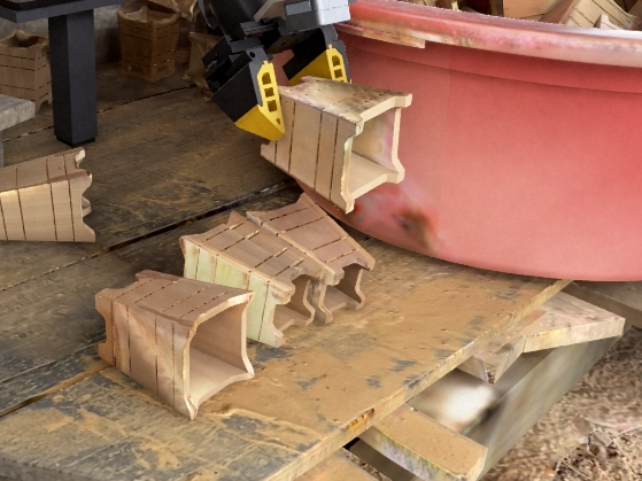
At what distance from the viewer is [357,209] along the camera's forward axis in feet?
3.09

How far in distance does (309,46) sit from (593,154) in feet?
0.90

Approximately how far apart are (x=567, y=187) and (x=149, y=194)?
46.7cm

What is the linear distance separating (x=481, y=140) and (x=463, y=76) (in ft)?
0.21

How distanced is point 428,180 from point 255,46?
0.23 metres

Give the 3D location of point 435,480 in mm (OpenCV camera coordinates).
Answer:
(84, 179, 675)

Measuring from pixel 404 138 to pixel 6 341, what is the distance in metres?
0.42

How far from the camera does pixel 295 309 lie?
794 millimetres

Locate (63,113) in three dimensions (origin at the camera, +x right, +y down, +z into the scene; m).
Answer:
(-0.340, -0.168, 1.106)

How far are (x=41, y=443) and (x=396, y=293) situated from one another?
0.39 m

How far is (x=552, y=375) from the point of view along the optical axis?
0.93 m

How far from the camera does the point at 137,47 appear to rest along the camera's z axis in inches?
54.54

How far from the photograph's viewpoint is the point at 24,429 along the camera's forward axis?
60.8 cm

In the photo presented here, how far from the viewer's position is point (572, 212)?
2.786 feet

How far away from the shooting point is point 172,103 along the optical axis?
131.6 centimetres

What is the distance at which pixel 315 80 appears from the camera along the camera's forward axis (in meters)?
0.77

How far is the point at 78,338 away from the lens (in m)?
0.72

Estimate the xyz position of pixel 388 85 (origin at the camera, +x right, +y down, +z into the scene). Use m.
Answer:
(0.064, -0.149, 0.832)
